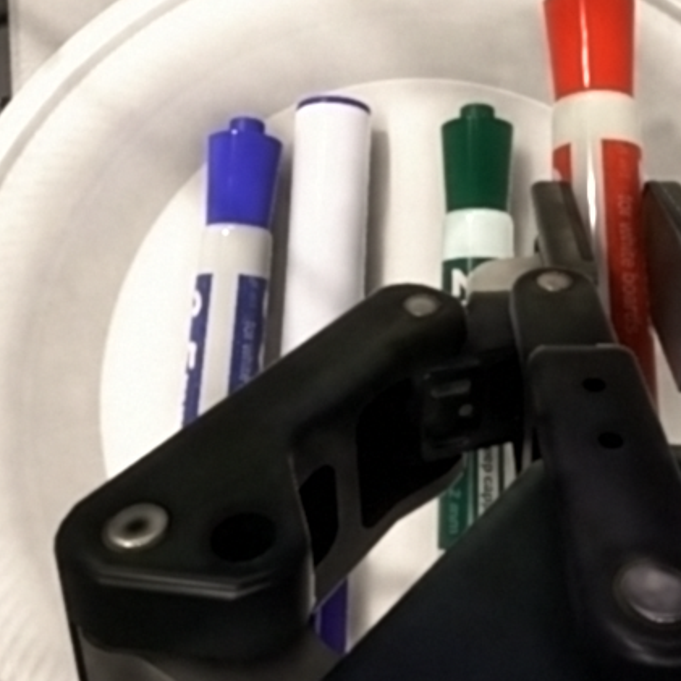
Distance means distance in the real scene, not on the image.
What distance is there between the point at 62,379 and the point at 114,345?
1.4 cm

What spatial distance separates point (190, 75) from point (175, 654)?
169mm

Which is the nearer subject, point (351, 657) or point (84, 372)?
point (351, 657)

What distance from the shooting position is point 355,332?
0.390ft

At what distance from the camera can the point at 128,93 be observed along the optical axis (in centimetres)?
22.8

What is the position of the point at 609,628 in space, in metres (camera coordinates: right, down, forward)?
(0.021, 0.021, 0.074)

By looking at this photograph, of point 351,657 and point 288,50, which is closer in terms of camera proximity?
point 351,657

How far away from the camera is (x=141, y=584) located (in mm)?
88

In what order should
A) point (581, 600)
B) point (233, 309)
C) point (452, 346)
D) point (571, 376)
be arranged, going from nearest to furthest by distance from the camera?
point (581, 600) < point (571, 376) < point (452, 346) < point (233, 309)

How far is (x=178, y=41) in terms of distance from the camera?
0.743ft

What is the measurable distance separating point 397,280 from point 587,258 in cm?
10.2

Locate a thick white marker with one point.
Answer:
(313, 269)

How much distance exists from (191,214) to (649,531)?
0.597ft

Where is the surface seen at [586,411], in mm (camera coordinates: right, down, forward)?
(25, 7, 95)

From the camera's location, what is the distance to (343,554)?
11.9 cm

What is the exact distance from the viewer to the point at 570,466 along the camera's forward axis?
89mm

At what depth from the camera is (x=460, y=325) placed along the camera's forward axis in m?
0.121

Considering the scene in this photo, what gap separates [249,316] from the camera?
224mm
